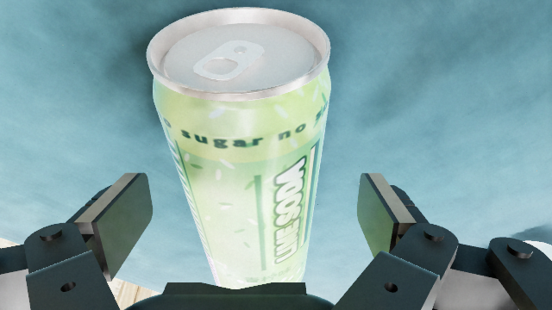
Q1. Please report the left/right offset of point (501, 140) from the gripper.
A1. right: 124 mm

Q2. Is the gripper to the left of point (523, 57) in the image? (yes/no)
A2. yes

Q3. Estimate the distance from the fingertips to point (480, 192).
A3. approximately 146 mm

